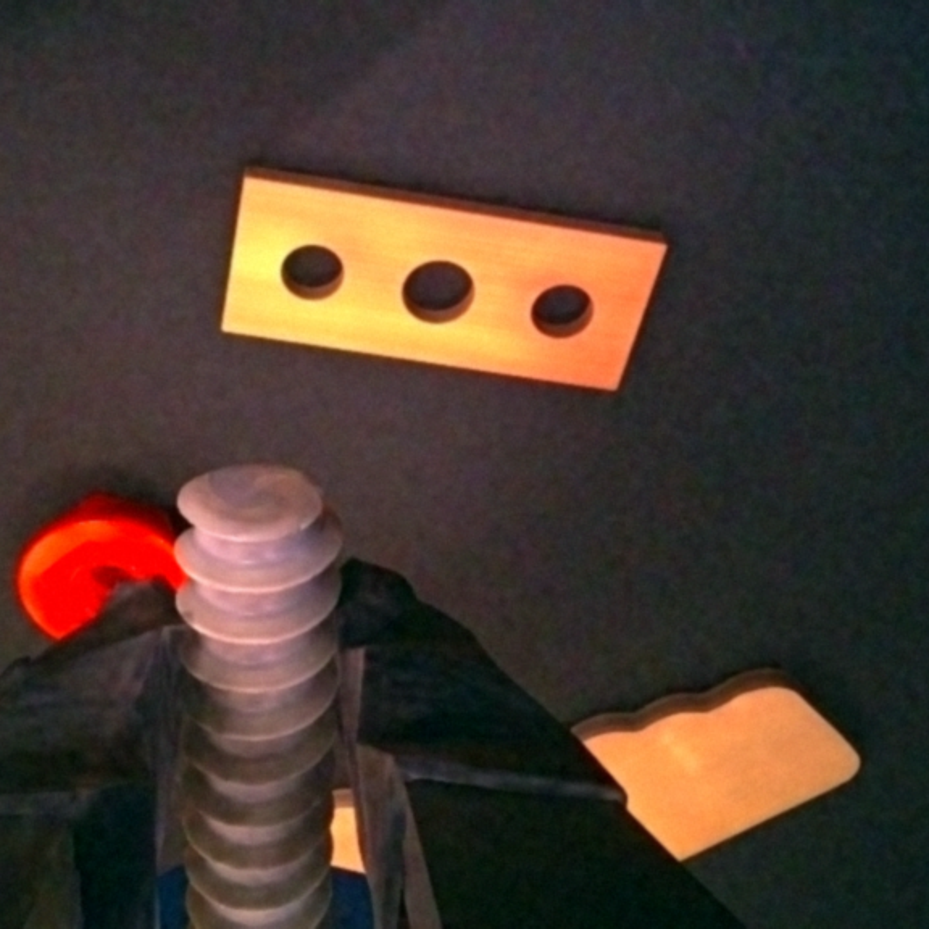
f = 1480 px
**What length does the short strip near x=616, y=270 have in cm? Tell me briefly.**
Around 7.0 cm, longest side.

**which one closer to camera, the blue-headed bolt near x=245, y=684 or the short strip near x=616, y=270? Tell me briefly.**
It looks like the blue-headed bolt is nearer.

